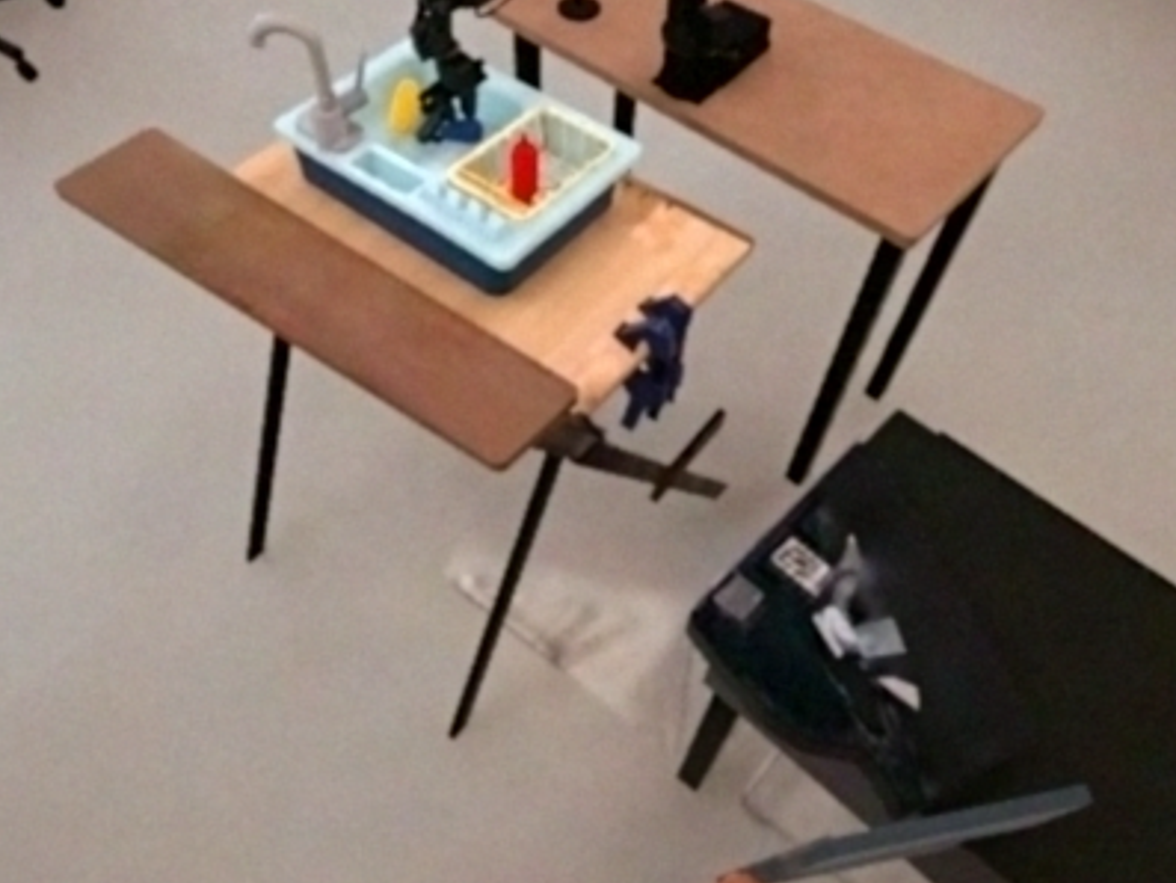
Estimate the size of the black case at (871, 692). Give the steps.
Actual size ≈ 30.0 cm
Edges: (770, 526), (936, 799)
Size in pixels = √((936 − 770)² + (799 − 526)²) = 320 px
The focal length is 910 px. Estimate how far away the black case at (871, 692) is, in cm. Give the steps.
Distance from the camera = focal length × actual size ÷ size in pixels = 910 × 30.0 ÷ 320 = 85.3 cm
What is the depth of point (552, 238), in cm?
109.3
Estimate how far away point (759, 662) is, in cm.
88.7
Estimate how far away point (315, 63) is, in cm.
102.0
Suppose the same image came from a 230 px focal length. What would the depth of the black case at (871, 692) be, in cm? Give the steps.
Distance from the camera = focal length × actual size ÷ size in pixels = 230 × 30.0 ÷ 320 = 21.6 cm
